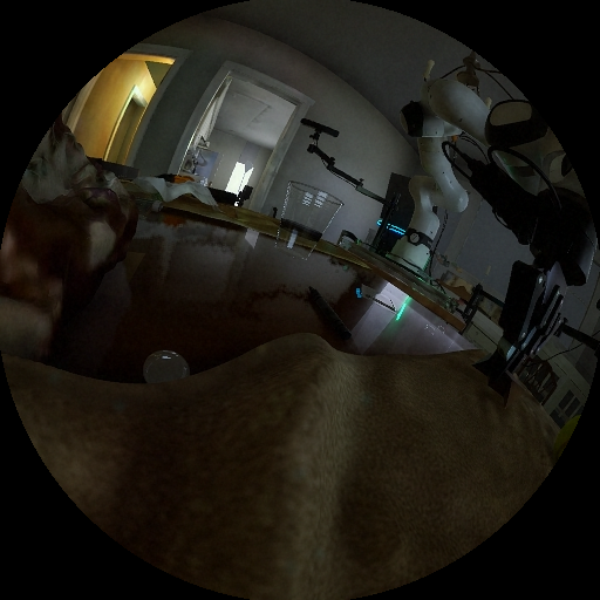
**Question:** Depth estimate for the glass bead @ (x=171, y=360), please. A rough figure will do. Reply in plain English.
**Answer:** 6cm.

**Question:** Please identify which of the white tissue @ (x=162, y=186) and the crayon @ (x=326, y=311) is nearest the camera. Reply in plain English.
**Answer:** That's the crayon.

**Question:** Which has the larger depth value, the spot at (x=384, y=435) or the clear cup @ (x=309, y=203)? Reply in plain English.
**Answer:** I'd go with the clear cup @ (x=309, y=203).

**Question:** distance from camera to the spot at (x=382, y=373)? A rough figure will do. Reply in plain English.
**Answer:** I'd say 11cm.

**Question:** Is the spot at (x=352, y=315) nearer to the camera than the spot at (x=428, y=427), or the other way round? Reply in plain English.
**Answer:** Going with the spot at (x=428, y=427).

